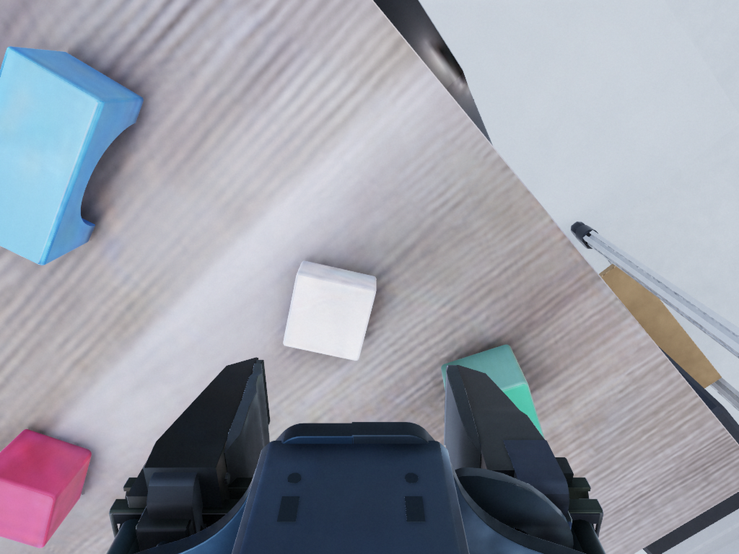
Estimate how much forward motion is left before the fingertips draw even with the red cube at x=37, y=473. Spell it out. thirty-seven millimetres
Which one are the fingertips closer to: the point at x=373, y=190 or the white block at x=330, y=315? the white block at x=330, y=315
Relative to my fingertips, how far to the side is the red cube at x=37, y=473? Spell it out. left: one hundred twenty-nine millimetres
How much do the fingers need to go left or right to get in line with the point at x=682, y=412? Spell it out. right: one hundred thirty-seven millimetres
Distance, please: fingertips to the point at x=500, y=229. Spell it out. eighty-six millimetres
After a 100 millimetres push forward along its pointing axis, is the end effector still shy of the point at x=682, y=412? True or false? false
